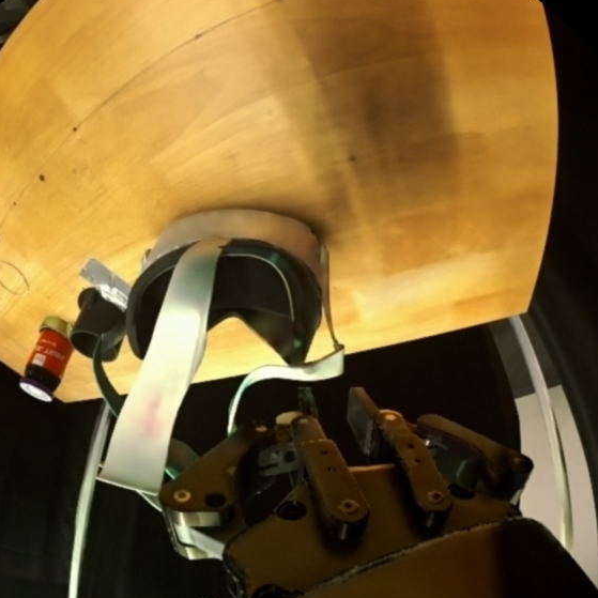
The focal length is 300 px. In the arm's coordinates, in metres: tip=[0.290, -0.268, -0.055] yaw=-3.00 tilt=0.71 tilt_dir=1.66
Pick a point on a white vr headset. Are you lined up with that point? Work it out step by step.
White vr headset: pixel (287, 269)
Spot straight below the gripper: (326, 366)
Offset right in the image ≈ -0.027 m
Offset up in the image ≈ 0.027 m
Image right, in the arm's axes = (cos(yaw), sin(yaw)) = (cos(-3.00), sin(-3.00)) = (-0.990, -0.141)
Image up, in the arm's axes = (-sin(yaw), cos(yaw)) = (0.141, -0.990)
Move = offset right × image right + offset up × image up = -0.027 × (-0.990, -0.141) + 0.027 × (0.141, -0.990) = (0.031, -0.023) m
New position = tip + move = (0.290, -0.268) + (0.031, -0.023) = (0.321, -0.291) m
Distance to move = √(0.031² + (-0.023)²) = 0.039 m
Lined up (within 0.02 m)? 0.039 ≥ 0.02, so no
